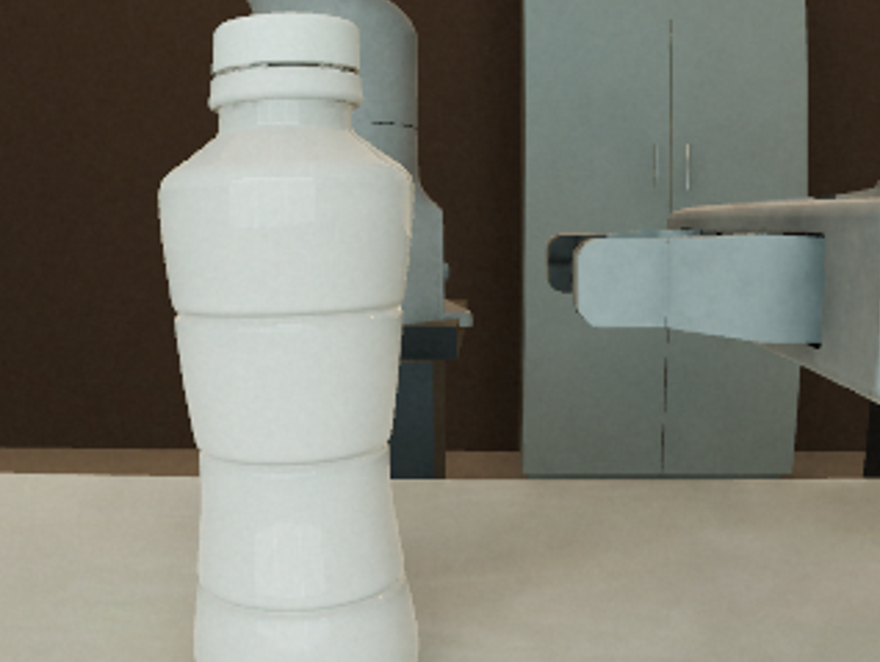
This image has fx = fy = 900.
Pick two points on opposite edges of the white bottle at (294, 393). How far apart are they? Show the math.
Actual size ≈ 5.4 cm
Endpoints: (185, 395), (395, 393)
Size in the image = √((395 − 185)² + (395 − 393)²) = 210 px
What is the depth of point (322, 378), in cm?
21.1
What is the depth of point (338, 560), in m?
0.225
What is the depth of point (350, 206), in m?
0.202
